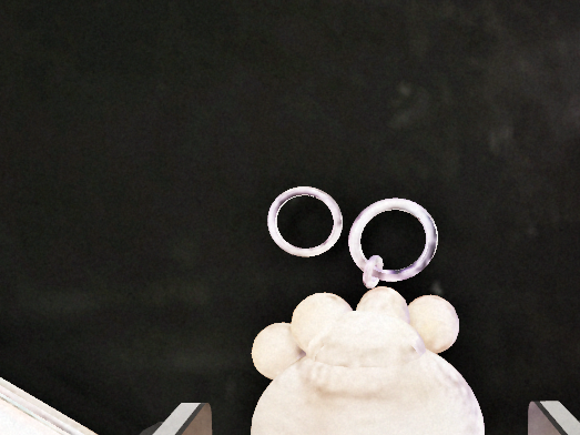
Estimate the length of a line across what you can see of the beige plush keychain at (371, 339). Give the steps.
Real span ≈ 6.2 cm
Endpoints: (255, 339), (455, 339)
Span in the image = 455 − 255 = 200 px
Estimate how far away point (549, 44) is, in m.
0.168
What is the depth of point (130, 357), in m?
0.178
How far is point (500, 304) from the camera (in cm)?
17.5
